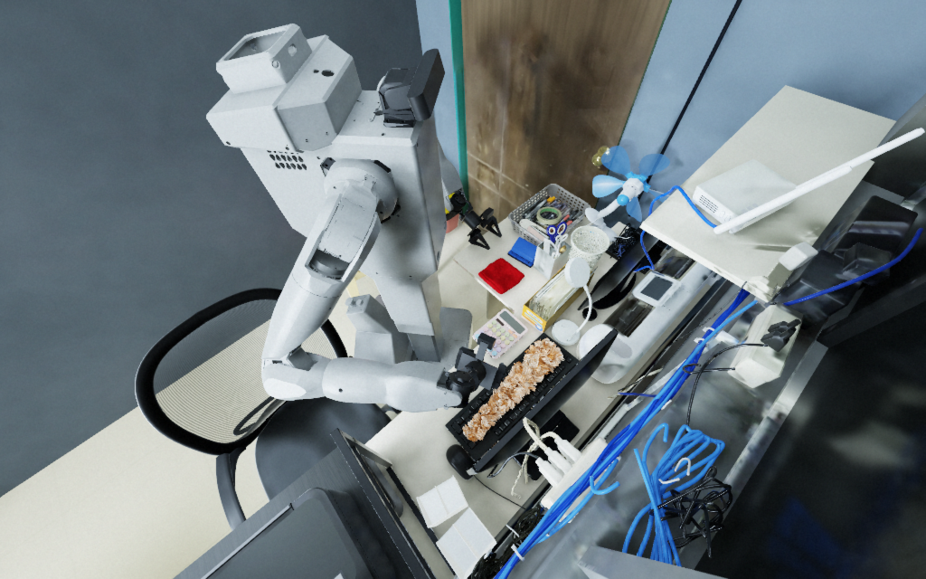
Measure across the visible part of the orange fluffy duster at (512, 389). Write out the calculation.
Physical size: about 39.5 cm
Endpoints: (467, 438), (555, 344)
Size in pixels = sqrt((555 - 467)^2 + (438 - 344)^2) = 129 px
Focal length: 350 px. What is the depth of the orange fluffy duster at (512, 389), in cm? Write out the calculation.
Depth = focal length * physical size / size in pixels = 350 * 39.5 / 129 = 107.2 cm
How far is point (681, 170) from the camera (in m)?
1.19
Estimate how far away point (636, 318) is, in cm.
109.5
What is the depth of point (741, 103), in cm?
95.7
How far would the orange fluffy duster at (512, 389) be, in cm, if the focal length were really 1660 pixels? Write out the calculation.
Depth = focal length * physical size / size in pixels = 1660 * 39.5 / 129 = 508.3 cm
